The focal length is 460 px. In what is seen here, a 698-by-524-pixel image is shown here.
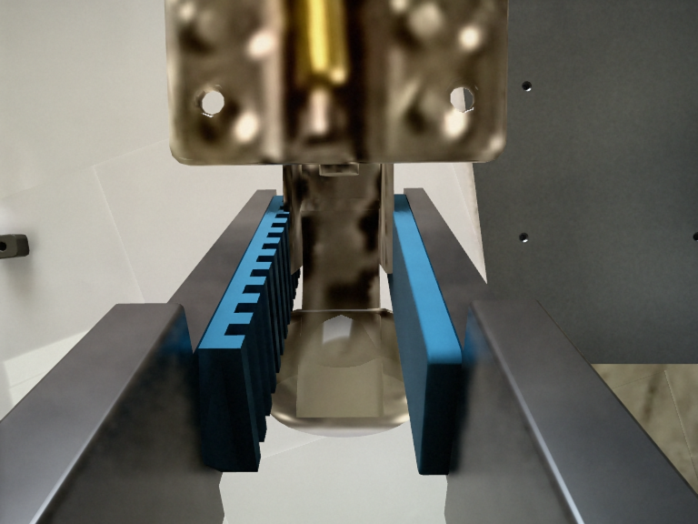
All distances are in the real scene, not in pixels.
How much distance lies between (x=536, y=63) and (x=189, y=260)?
22.21 inches

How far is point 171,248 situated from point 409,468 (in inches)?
5.39

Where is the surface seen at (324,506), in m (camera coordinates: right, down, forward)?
(-0.011, 0.105, 0.196)

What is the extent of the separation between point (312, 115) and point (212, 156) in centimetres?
1.7

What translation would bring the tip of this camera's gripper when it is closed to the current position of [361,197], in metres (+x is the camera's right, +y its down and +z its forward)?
(0.004, -0.007, 0.002)

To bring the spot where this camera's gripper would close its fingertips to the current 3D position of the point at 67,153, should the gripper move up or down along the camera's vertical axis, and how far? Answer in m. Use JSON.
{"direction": "up", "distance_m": 0.039}

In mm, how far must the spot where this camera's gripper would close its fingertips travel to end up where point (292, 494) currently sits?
153

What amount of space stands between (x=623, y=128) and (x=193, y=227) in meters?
0.603

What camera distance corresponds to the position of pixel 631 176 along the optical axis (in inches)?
23.42

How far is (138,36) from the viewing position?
0.606 feet

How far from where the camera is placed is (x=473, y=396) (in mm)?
37

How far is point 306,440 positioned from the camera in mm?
194

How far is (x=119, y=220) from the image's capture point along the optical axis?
18.9 cm

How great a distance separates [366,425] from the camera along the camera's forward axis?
96 mm

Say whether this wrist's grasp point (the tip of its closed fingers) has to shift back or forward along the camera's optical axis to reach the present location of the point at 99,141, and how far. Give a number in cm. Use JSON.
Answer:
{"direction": "forward", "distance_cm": 10.0}

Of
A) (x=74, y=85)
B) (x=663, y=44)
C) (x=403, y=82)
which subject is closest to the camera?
(x=403, y=82)

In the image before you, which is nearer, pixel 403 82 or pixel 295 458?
pixel 403 82

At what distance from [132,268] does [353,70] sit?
0.154 metres

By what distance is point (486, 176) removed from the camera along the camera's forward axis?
0.596m

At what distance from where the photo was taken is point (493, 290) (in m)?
0.606

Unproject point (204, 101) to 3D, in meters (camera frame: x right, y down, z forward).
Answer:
(-0.059, -0.066, 0.186)

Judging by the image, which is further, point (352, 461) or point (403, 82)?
point (352, 461)

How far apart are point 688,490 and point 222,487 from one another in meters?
0.207

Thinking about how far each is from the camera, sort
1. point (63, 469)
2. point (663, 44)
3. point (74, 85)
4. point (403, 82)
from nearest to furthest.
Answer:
1. point (63, 469)
2. point (403, 82)
3. point (74, 85)
4. point (663, 44)

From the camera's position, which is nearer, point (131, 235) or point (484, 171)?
point (131, 235)

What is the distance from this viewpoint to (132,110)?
187 mm

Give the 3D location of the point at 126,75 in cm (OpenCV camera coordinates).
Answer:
(-9.1, -7.6, 18.6)
